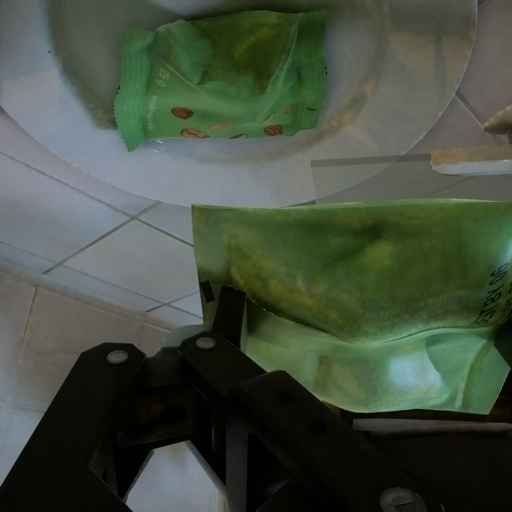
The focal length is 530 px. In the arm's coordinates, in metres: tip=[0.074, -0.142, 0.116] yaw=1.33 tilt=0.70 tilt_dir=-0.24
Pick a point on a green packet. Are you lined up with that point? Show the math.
Green packet: at (209, 83)
Where the gripper would land if it went straight down: (360, 167)
Gap right in the image ~ -0.059 m
Gap up in the image ~ 0.008 m
Image right, in the arm's axes = (cos(yaw), sin(yaw)) = (cos(1.33), sin(1.33)) = (0.238, 0.971)
Image up, in the arm's axes = (-sin(yaw), cos(yaw)) = (-0.971, 0.238)
Move = gap right * image right + gap up * image up = -0.059 * (0.238, 0.971) + 0.008 * (-0.971, 0.238) = (-0.022, -0.055) m
Goal = tip + move = (0.074, -0.142) + (-0.022, -0.055) = (0.052, -0.197) m
Distance to move = sqrt((-0.022)**2 + (-0.055)**2) = 0.059 m
Lined up (within 0.02 m)? 0.059 >= 0.02, so no
